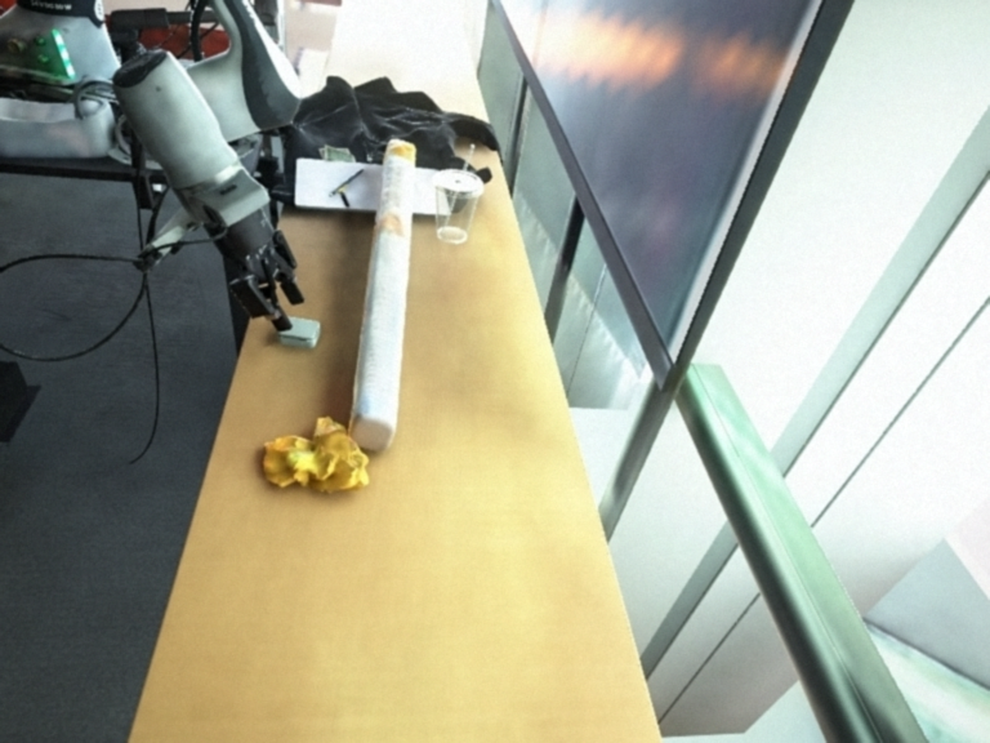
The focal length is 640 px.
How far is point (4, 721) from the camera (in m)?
1.122
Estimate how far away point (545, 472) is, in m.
0.818
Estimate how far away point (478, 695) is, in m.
0.597
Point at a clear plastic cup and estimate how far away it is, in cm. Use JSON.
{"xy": [456, 221], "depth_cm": 118.3}
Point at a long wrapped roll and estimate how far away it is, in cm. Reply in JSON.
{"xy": [396, 196], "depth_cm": 114.8}
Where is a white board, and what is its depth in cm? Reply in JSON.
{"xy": [316, 185], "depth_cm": 125.5}
